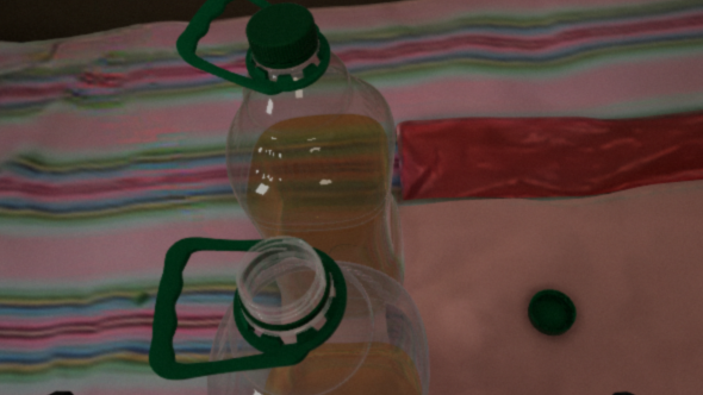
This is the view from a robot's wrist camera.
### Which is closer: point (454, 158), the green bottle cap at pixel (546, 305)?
the green bottle cap at pixel (546, 305)

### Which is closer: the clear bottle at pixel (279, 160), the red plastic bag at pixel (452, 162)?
the clear bottle

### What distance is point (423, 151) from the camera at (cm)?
60 cm

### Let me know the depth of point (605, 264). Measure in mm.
524 mm

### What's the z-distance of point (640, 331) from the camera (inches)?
19 in

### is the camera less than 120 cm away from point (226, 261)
yes

